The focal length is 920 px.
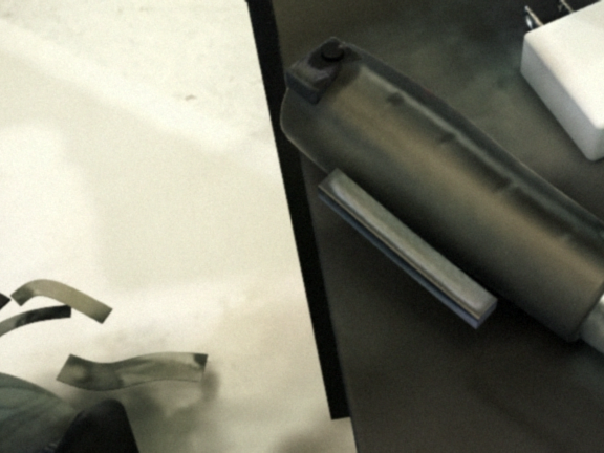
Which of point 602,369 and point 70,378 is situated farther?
point 70,378

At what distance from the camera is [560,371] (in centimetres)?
27.5

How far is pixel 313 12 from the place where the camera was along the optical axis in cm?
36.3

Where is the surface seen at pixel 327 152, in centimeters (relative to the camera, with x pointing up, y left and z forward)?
(2.3, -0.8, 29.2)

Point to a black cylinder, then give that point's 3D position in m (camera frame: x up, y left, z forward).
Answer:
(514, 236), at (-0.003, -0.061, 0.261)

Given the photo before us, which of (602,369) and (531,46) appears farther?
(531,46)

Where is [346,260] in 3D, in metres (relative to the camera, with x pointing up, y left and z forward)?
(-0.011, -0.015, 0.304)

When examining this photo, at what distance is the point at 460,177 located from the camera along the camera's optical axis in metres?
0.269

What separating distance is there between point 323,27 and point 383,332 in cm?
13.2

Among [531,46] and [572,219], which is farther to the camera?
[531,46]

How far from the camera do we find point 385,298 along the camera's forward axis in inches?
11.60

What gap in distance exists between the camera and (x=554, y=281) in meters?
0.256

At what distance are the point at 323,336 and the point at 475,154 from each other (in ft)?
2.384

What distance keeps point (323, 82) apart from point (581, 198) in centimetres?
9.5

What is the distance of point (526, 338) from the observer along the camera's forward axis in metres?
0.282

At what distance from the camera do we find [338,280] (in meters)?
0.300

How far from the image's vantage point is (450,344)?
0.284 meters

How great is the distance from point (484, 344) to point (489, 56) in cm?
11.6
